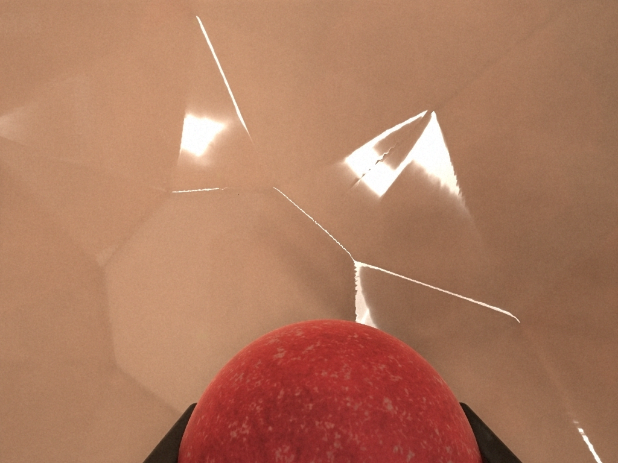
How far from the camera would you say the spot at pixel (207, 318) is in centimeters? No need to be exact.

14 centimetres

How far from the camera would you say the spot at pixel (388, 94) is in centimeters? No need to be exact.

11 centimetres

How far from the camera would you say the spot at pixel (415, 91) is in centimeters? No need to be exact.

11 centimetres

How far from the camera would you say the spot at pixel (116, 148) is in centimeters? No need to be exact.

12 centimetres

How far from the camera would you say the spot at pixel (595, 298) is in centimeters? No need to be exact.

11 centimetres

